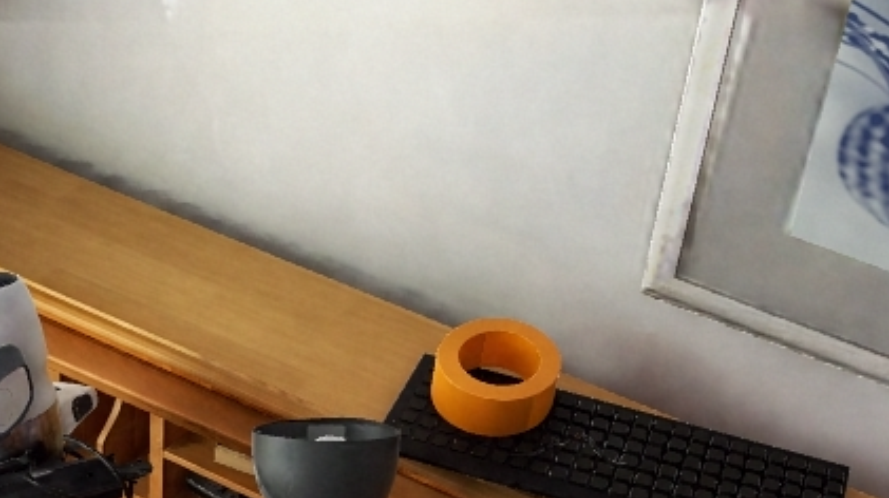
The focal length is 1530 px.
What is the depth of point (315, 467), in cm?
125.9
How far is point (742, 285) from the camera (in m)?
1.48
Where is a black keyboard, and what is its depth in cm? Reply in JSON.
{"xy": [801, 492], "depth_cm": 143.3}
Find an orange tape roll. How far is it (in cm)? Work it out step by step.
Location: (539, 357)
Endpoints: (435, 366), (555, 386)
Size in the image = √((555 - 435)² + (386 - 366)²) = 122 px
Real size ≈ 11.4 cm
Depth = focal length × real size / size in the image = 1530 × 11.4 / 122 = 143.0 cm
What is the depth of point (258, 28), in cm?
160.6
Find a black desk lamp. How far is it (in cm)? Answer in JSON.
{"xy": [307, 461], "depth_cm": 126.0}
